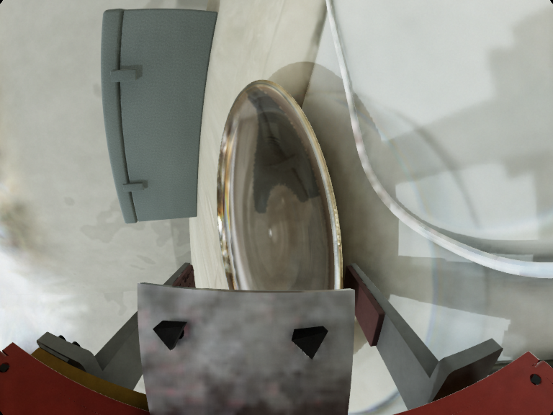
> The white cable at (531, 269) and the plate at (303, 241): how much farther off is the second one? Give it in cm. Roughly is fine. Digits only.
16
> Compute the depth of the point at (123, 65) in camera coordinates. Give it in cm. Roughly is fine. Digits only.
54
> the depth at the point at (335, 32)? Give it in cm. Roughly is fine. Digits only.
13
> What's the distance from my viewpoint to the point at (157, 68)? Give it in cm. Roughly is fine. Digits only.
60
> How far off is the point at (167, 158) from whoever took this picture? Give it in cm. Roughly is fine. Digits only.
84
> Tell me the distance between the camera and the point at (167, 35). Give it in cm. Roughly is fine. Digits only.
54
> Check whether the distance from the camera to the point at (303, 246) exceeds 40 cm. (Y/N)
N
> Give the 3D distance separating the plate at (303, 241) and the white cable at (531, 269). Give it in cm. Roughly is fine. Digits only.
17
